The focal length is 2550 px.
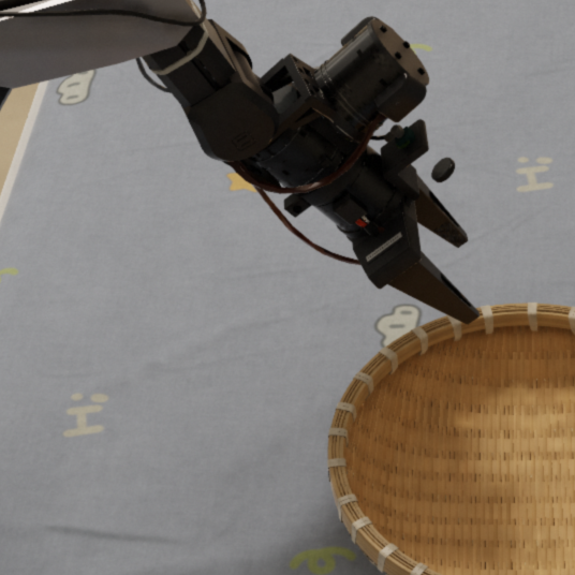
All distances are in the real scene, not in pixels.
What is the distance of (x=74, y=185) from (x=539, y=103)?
1.332 feet

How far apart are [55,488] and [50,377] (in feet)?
0.404

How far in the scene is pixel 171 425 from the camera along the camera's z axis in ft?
6.311

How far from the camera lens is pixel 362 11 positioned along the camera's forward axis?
2322mm

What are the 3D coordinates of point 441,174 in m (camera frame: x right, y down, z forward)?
(0.107, -0.078, 1.760)

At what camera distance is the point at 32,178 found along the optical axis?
2176 millimetres

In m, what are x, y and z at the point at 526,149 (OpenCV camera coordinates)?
(0.202, -0.117, 2.150)

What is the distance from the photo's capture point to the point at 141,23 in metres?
1.549

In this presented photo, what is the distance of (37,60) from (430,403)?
1.580ft

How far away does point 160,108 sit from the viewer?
222.9cm

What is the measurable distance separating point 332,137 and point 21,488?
0.375 m

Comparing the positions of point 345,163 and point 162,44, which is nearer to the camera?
point 162,44

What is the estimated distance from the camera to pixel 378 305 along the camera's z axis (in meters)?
2.012

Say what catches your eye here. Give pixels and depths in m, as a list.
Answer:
- tan woven basket [455, 469]: 1.852 m

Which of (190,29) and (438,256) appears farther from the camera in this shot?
(438,256)

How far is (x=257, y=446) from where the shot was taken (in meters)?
1.899

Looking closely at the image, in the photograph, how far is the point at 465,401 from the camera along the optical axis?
1.885 m

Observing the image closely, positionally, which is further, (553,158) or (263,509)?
(553,158)
